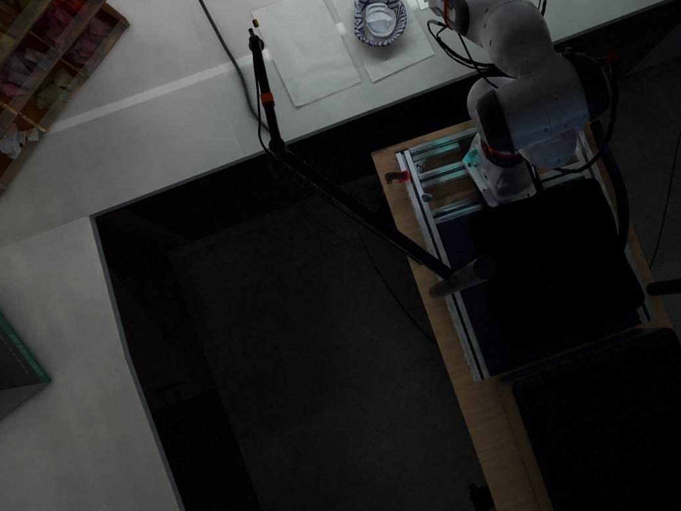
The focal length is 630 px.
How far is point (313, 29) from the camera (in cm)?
164.0
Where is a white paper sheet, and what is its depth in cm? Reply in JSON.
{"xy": [297, 35], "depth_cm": 163.5}
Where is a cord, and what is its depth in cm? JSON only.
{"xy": [208, 17], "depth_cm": 156.5}
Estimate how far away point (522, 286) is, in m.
1.54
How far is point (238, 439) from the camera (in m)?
2.33
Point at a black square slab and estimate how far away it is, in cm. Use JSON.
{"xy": [574, 437], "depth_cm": 144.7}
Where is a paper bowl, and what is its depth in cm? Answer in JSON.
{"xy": [359, 7], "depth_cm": 161.8}
